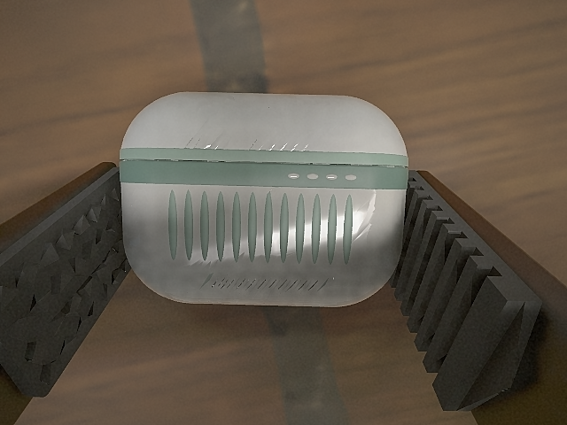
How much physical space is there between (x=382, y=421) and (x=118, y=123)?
0.14 metres

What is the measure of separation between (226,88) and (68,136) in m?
0.05

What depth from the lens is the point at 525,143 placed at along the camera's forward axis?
9.7 centimetres

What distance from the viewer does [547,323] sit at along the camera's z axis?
32 millimetres

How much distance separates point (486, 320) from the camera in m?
0.04

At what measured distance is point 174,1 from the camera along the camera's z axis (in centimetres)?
9.0

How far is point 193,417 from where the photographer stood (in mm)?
106

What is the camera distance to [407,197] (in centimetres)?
6.1

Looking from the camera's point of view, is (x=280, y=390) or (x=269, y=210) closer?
(x=269, y=210)

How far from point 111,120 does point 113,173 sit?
1.67 inches

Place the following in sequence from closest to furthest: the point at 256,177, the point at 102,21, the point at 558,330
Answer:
the point at 558,330
the point at 256,177
the point at 102,21

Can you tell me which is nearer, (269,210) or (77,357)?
(269,210)

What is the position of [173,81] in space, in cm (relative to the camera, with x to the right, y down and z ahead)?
(-3.4, -4.1, 9.3)

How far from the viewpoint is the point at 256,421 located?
0.350 feet

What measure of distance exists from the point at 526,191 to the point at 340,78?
0.237 ft

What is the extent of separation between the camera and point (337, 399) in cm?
10.6

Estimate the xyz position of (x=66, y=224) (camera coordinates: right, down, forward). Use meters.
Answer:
(-0.035, 0.002, 0.048)
